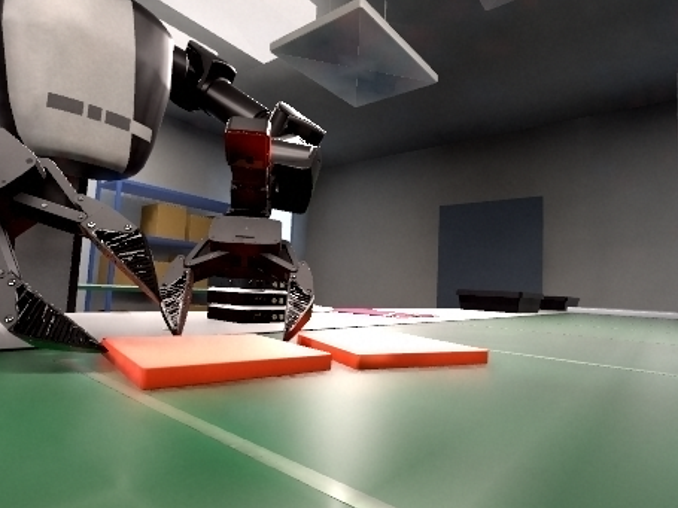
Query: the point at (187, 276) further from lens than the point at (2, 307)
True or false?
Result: true
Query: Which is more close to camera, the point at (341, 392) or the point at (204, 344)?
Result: the point at (341, 392)
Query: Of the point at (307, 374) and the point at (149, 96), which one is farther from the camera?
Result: the point at (149, 96)
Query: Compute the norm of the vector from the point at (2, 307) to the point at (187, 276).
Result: ~6.5 inches
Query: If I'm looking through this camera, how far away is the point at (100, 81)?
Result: ~27.6 inches
